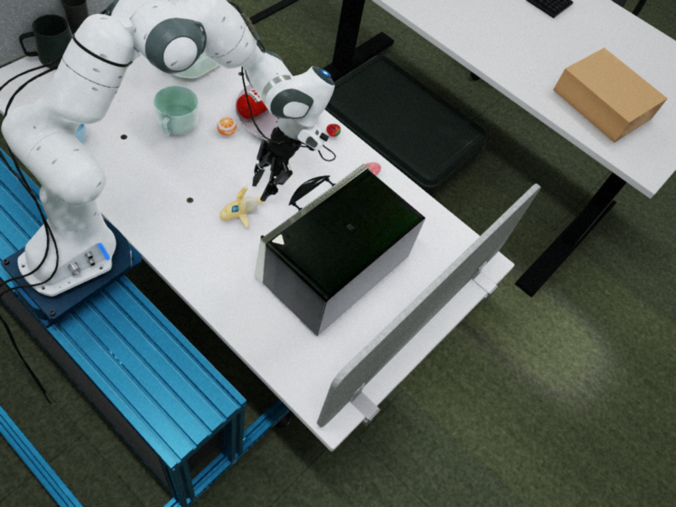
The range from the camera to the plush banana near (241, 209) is 1.75 metres.
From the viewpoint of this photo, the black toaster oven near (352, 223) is 1.59 metres away.
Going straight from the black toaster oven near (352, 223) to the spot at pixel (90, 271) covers 0.64 metres.
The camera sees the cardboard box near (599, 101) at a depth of 1.93 metres.
